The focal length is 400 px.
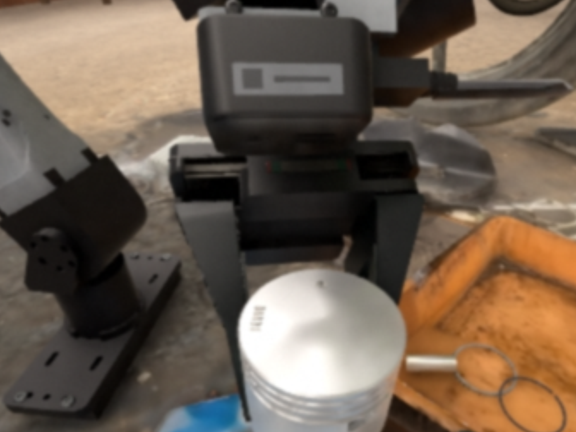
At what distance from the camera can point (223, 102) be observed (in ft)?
0.310

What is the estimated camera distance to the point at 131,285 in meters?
0.371

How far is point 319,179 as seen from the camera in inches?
6.11

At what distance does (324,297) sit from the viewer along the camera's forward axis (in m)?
0.131

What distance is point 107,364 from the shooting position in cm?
33.6

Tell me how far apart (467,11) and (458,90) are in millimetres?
86

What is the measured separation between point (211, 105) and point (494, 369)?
1.148 ft

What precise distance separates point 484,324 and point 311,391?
0.338 meters

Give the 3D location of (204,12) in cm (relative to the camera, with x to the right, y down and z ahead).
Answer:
(-1.9, -4.8, 10.8)

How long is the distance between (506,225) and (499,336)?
155mm

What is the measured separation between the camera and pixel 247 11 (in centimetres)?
10.8

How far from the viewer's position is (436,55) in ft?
2.572

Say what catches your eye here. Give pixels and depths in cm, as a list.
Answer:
- silver piston [335, 359]: 11.0 cm

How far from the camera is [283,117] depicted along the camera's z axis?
0.096 meters

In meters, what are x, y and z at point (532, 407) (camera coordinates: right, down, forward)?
(0.204, 0.160, 0.292)
